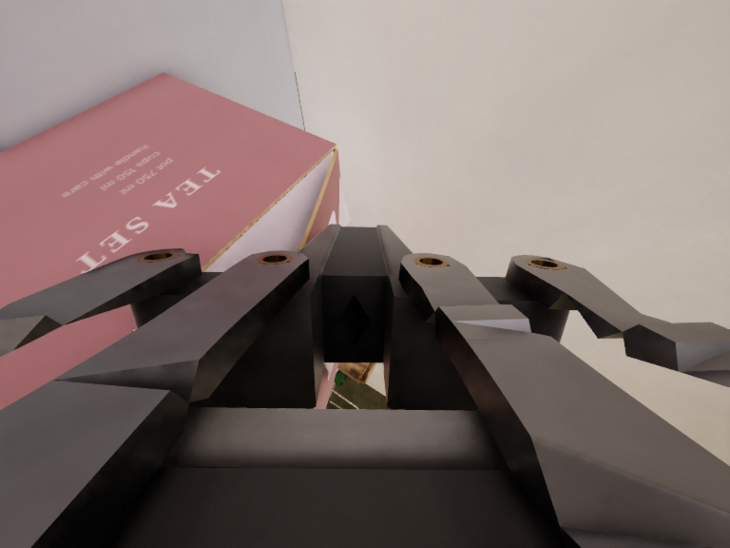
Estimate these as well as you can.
In this picture, how far from the camera is the spot at 701,8?
Answer: 12 cm
please estimate depth for the spot at 574,25
Answer: 15 cm
I need to know which of the spot at 194,29 and the spot at 401,105 is farther from the camera.
Answer: the spot at 401,105
the depth at the spot at 452,74?
Answer: 19 cm
